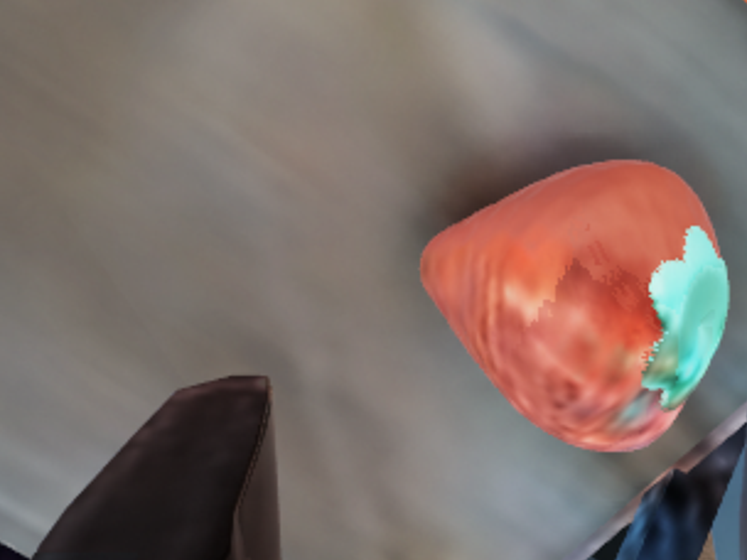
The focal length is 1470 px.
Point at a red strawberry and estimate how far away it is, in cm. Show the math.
Pixel: (593, 364)
Edge pixels: (524, 186), (676, 414)
Apparent size = sqrt((676 - 524)**2 + (414 - 186)**2) = 274 px
True size ~ 3.8 cm
Distance from the camera = focal length * true size / apparent size = 1470 * 3.8 / 274 = 20.4 cm
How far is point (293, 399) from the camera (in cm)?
24.9
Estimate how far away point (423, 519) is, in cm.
26.1
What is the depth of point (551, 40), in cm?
21.3
